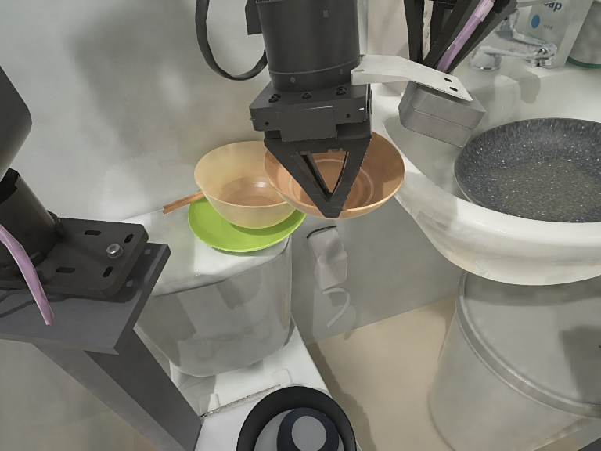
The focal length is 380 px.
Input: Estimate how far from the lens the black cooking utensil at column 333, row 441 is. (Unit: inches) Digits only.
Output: 25.2
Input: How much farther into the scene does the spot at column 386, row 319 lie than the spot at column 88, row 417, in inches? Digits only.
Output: 16.6
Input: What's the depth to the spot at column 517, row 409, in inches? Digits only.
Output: 26.0
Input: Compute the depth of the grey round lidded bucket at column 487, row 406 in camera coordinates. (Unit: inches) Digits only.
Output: 28.5
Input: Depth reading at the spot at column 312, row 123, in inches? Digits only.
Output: 8.0
